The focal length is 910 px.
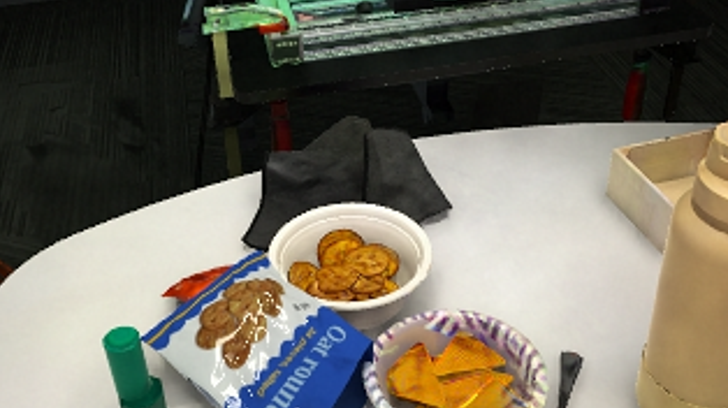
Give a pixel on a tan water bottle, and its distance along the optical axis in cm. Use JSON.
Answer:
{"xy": [689, 365], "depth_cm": 70.7}

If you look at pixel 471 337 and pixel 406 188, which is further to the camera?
pixel 406 188

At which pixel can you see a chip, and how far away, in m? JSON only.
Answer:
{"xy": [413, 374], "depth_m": 0.785}

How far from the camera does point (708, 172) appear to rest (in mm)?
650

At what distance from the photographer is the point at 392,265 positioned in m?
0.903

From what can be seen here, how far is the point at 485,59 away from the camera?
109.4cm

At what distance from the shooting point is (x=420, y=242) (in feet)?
2.878

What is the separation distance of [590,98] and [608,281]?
1.813 metres

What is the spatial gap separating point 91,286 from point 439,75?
0.474 meters

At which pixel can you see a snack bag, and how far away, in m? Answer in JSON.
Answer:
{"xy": [246, 344], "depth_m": 0.784}

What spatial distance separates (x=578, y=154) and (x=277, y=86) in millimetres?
365

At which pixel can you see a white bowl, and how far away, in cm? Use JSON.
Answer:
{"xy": [379, 223], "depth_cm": 91.9}

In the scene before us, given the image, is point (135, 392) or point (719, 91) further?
point (719, 91)

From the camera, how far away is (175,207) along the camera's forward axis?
103.1cm

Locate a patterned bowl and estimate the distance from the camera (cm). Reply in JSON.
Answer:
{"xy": [504, 334], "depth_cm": 81.0}

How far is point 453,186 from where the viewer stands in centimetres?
104.9

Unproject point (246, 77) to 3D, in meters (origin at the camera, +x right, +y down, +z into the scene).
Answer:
(-0.141, -0.152, 1.080)

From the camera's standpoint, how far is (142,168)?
7.947 ft

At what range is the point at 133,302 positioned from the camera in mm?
903

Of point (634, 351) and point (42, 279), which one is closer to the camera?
point (634, 351)

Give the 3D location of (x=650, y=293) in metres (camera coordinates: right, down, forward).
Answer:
(0.272, 0.085, 0.900)

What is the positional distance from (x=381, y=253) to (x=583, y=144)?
34.0cm
